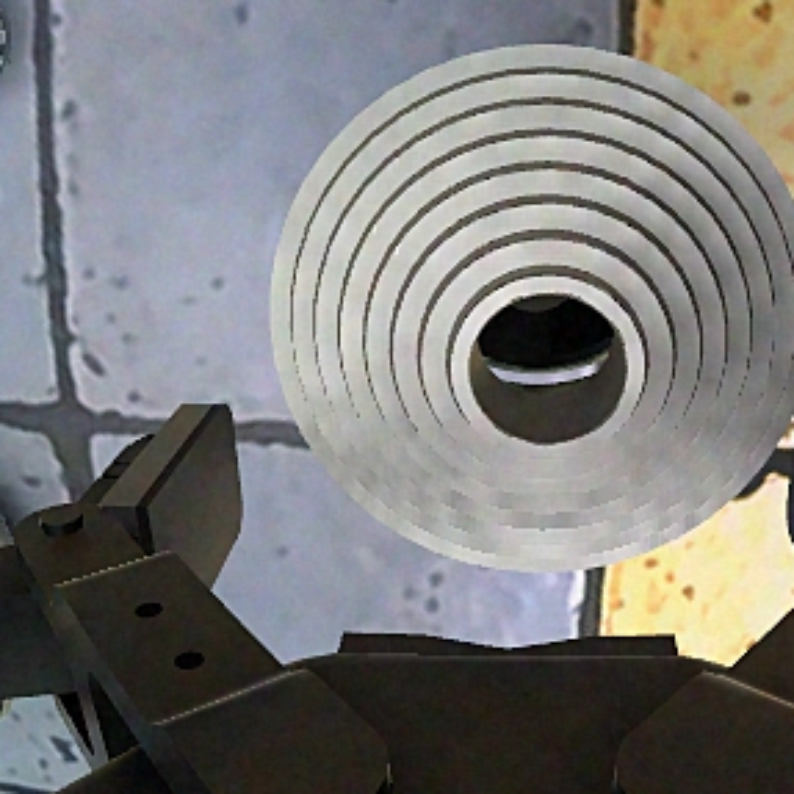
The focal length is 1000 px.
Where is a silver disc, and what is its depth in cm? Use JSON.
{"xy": [513, 125], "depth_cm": 12.1}
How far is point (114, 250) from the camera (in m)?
0.257
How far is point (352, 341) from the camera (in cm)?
12.7
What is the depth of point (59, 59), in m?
0.242
